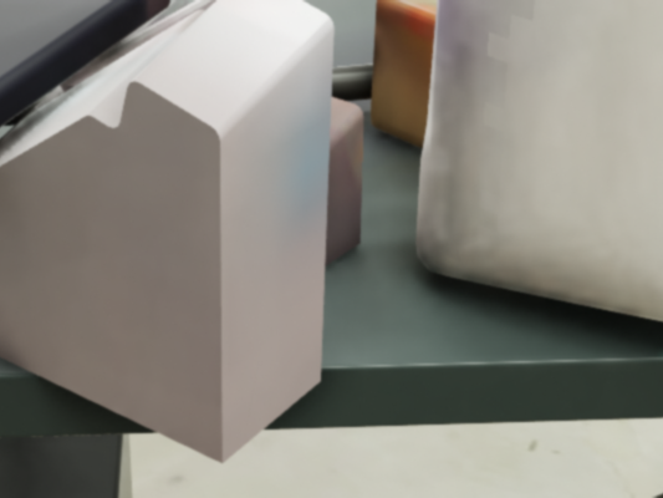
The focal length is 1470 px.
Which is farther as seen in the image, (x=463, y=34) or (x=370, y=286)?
(x=370, y=286)

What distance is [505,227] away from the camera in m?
0.375

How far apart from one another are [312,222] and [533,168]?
0.063m

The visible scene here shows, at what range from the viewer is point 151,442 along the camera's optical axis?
5.581ft

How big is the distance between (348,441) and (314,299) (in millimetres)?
1383

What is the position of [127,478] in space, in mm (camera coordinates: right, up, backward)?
(-134, -151, -970)

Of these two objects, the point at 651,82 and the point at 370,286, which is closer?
the point at 651,82

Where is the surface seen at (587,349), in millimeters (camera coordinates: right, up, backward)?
(66, -26, -380)

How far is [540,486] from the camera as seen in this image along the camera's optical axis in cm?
164.4

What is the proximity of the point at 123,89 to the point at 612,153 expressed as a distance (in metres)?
0.117

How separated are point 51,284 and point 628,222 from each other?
0.138 meters

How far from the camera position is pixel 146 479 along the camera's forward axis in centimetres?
163.8

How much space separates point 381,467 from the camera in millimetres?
1669

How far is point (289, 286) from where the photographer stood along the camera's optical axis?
0.334 meters

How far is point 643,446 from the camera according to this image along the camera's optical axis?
1.716 meters

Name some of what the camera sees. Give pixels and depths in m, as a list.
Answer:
- pale angular block (218, 252): 0.306 m

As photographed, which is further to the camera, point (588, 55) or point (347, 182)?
point (347, 182)

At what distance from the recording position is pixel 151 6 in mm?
371
